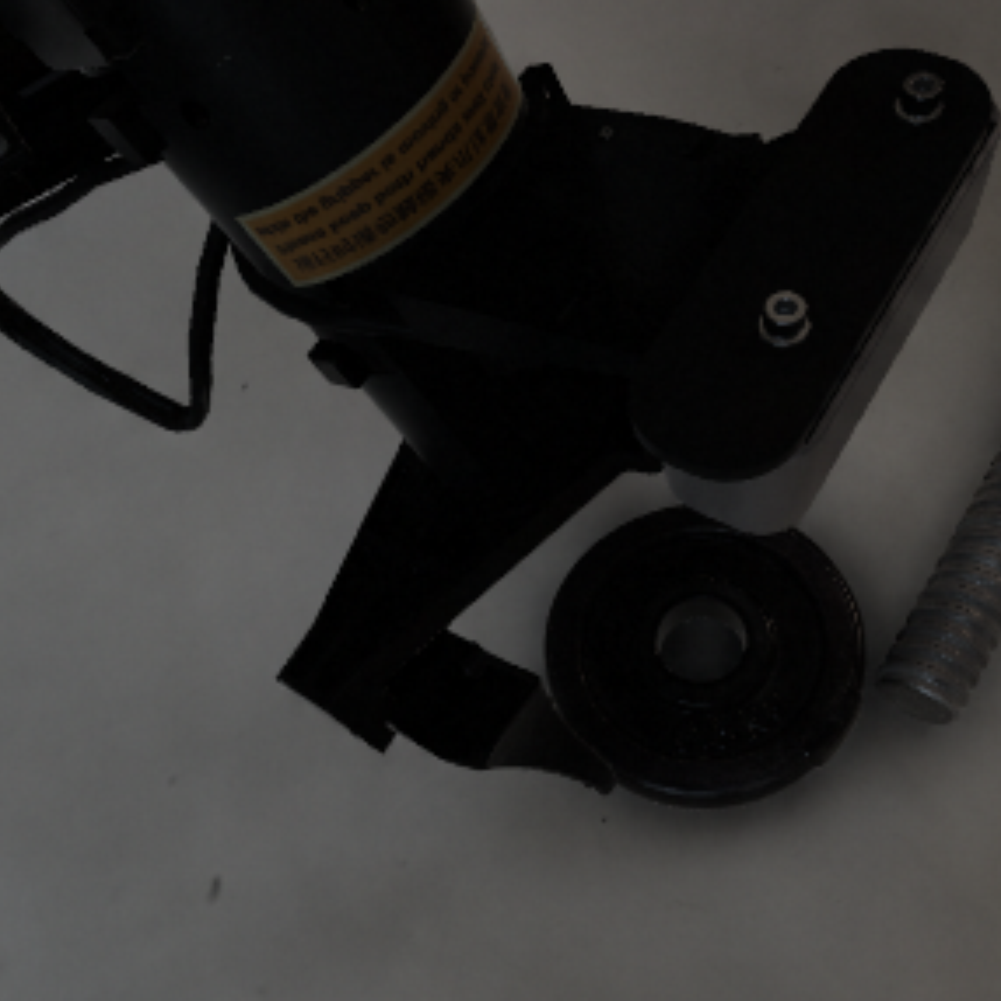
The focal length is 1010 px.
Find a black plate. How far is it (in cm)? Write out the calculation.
Location: (813, 715)
Opposite edges: (606, 535), (811, 772)
Size in the image = √((811 − 606)² + (772 − 535)²) = 313 px
True size ≈ 9.2 cm
Depth = focal length × true size ÷ size in the image = 1010 × 9.2 ÷ 313 = 29.7 cm
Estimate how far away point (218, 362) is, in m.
0.377
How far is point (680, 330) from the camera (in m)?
0.143
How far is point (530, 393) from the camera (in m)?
0.184
